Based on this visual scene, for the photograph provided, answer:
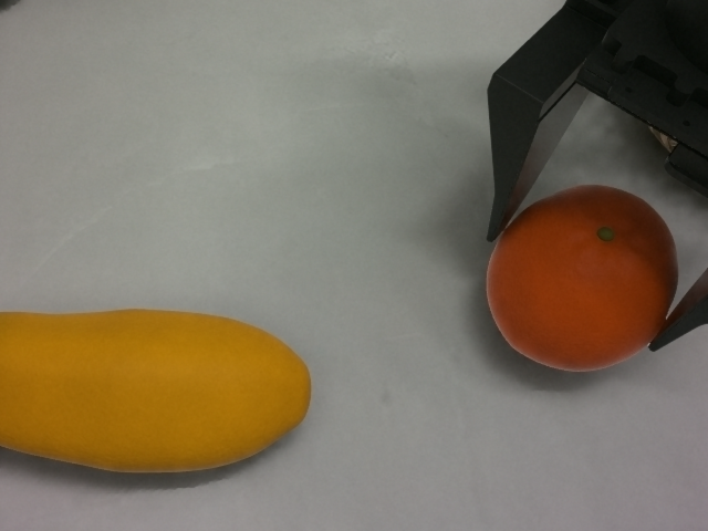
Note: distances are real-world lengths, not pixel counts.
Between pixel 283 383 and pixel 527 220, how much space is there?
0.115 meters

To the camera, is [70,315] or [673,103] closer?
[673,103]

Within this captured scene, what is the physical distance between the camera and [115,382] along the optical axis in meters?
0.245

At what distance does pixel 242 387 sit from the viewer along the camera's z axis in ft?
0.842

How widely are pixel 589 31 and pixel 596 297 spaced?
0.319 feet

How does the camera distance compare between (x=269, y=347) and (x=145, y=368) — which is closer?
(x=145, y=368)

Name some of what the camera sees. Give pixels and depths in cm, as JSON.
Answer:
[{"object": "orange fruit", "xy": [559, 257], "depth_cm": 28.5}, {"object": "yellow elongated fruit", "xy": [156, 393], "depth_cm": 24.7}]

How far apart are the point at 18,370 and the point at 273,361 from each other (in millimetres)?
83

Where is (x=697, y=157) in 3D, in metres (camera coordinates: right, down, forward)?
(0.105, -0.033, 0.235)

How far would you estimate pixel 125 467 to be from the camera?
25.5 centimetres

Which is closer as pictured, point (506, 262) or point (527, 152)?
point (527, 152)

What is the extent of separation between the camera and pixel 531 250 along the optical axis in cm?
29.2

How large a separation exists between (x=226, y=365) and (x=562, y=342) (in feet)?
0.411

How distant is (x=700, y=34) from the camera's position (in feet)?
0.768

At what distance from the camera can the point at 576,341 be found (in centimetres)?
28.6

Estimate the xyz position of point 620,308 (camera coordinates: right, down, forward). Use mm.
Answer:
(97, 16, 280)

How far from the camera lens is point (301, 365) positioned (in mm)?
278

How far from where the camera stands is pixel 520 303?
29.2 cm
